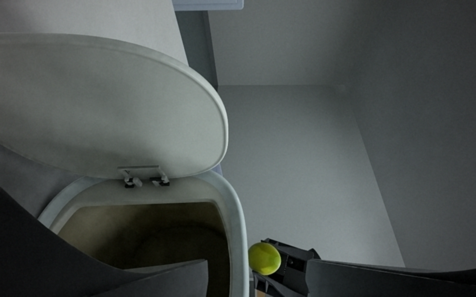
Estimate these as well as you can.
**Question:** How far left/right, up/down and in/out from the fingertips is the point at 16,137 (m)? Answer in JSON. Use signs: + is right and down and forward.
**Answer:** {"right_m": -0.116, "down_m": -0.055, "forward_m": 0.024}

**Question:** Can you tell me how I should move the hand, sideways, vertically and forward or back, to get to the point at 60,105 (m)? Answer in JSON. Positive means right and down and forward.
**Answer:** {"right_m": -0.081, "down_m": -0.072, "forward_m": 0.011}

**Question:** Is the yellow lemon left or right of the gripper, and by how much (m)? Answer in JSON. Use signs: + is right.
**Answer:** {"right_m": 0.030}

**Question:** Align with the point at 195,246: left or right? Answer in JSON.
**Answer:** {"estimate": "left"}

